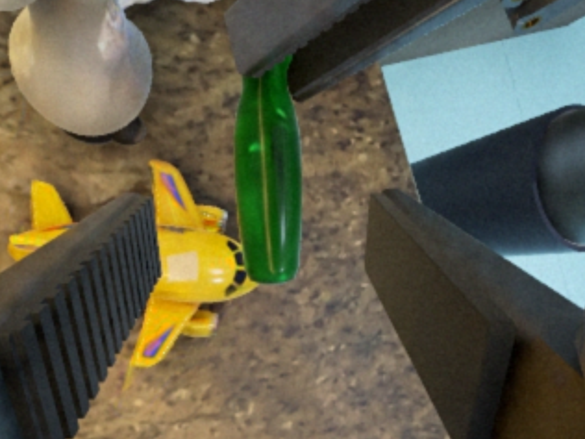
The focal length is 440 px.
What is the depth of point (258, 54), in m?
0.13
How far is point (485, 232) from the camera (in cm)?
58.1
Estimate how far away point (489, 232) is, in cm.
57.6
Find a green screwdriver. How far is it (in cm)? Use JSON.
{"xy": [278, 213], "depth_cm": 14.1}
